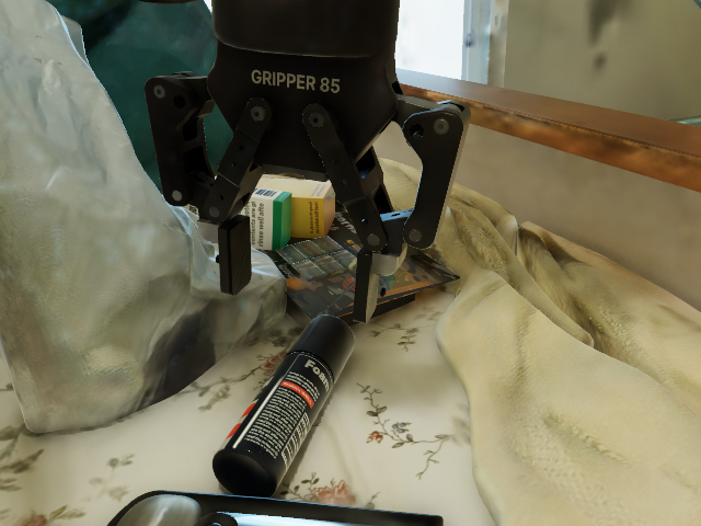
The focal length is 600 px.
What's the range from the camera to the spot at pixel (498, 500)? Use a full sentence.

The range from the camera to the spot at pixel (498, 500) is 10.3 in.

What's the range from the camera to the spot at pixel (629, 510)? Use a full sentence.

The range from the camera to the spot at pixel (629, 510) is 8.8 in.

What's the range from the camera to the spot at pixel (59, 92)? Use a full sentence.

The range from the camera to the spot at pixel (59, 92) is 13.3 in.

What's the range from the camera to the spot at pixel (294, 422)? Use a full sentence.

The range from the camera to the spot at pixel (294, 422) is 12.1 in.

What's the range from the camera to the spot at pixel (180, 309)? Use a full sentence.

The range from the camera to the spot at pixel (180, 309) is 13.9 in.

What's the range from the camera to the spot at pixel (318, 53)? Use a full sentence.

The range from the camera to the spot at pixel (318, 53) is 8.5 in.

How far is the spot at pixel (262, 412) from me, looking through this camera? Use a full sentence.

The spot at pixel (262, 412) appears at a camera distance of 11.9 in.

The spot at pixel (318, 53) and the spot at pixel (294, 422): distance? Use a full sentence.

The actual distance between the spot at pixel (318, 53) and the spot at pixel (294, 422) is close to 7.2 in.

